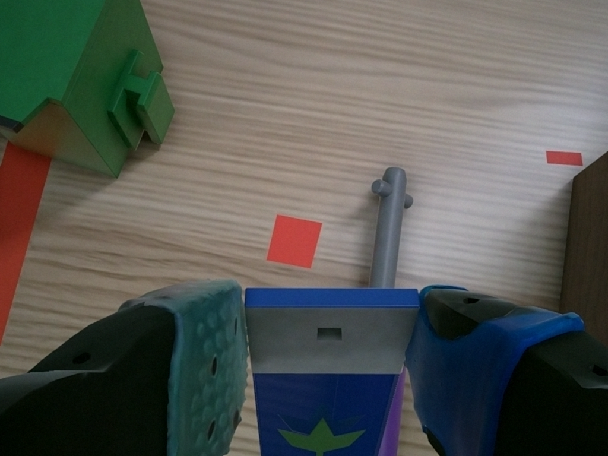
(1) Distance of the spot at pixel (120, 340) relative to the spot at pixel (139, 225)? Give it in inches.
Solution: 8.2 inches
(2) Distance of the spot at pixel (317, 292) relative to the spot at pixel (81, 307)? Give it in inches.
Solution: 7.6 inches
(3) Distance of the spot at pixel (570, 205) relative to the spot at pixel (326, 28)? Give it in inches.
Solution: 5.1 inches
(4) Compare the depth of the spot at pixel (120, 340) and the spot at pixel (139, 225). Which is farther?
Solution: the spot at pixel (139, 225)
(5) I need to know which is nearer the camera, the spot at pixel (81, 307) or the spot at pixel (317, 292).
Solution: the spot at pixel (317, 292)
